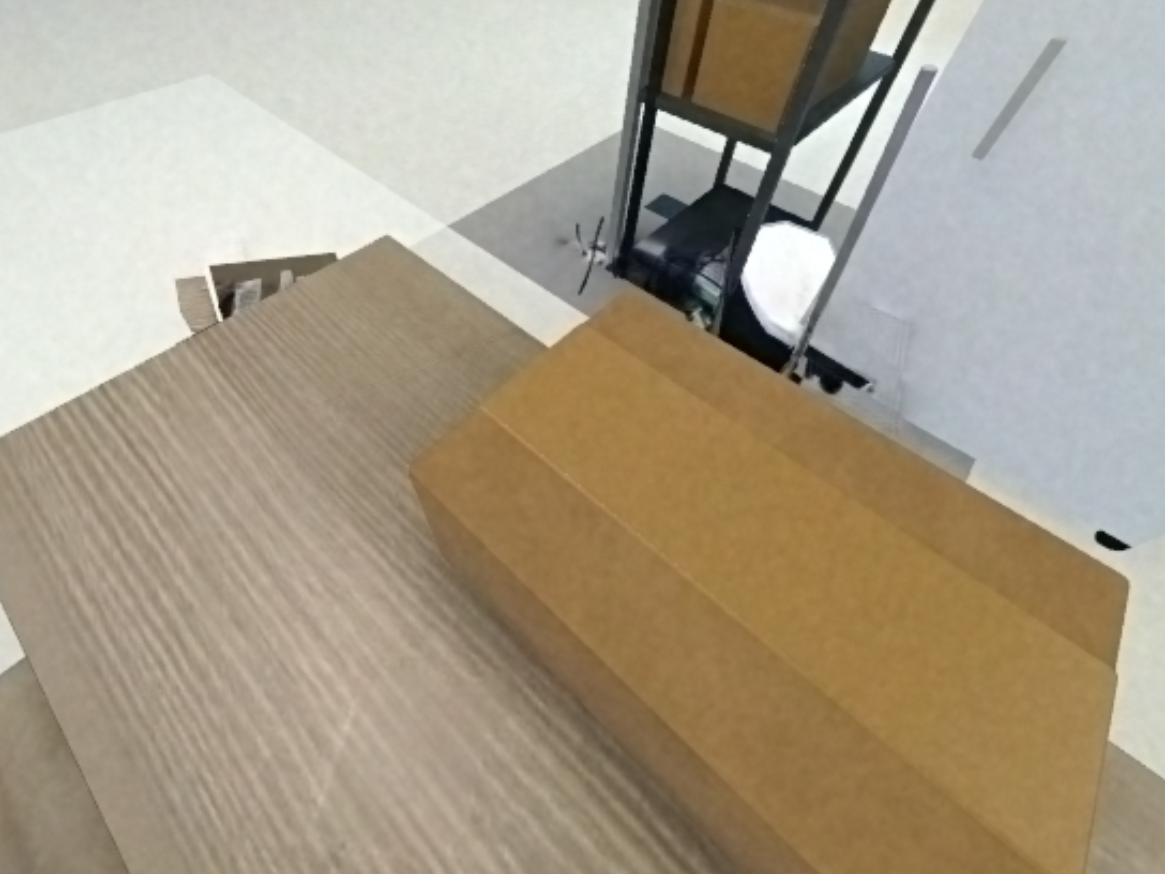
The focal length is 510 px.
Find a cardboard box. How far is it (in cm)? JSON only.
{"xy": [939, 622], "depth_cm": 11.2}
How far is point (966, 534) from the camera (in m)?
0.12
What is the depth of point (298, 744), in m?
0.15
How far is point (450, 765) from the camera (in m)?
0.14
